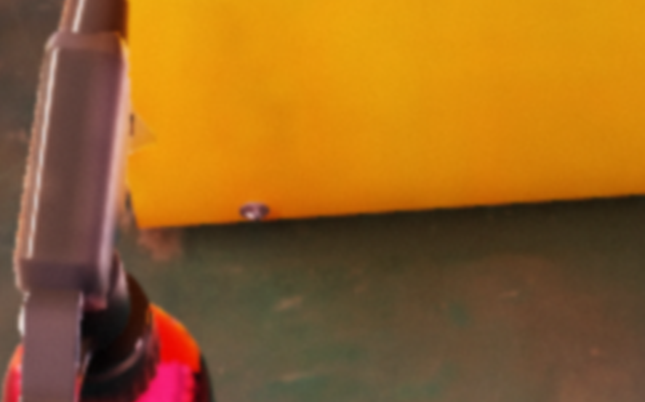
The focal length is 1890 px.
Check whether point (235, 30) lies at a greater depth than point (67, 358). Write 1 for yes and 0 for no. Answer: 1
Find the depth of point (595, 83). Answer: 524 millimeters
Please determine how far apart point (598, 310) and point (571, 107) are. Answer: 63 millimeters
